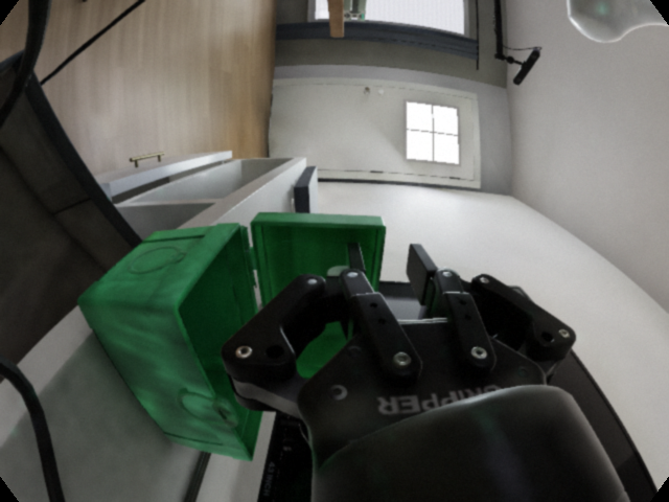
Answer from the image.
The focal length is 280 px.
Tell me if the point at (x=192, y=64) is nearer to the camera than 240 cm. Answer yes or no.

yes

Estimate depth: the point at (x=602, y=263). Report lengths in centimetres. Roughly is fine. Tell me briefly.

From the viewpoint of this photo, the point at (x=602, y=263) is 118 cm away.

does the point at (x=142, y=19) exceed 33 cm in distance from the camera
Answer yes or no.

yes

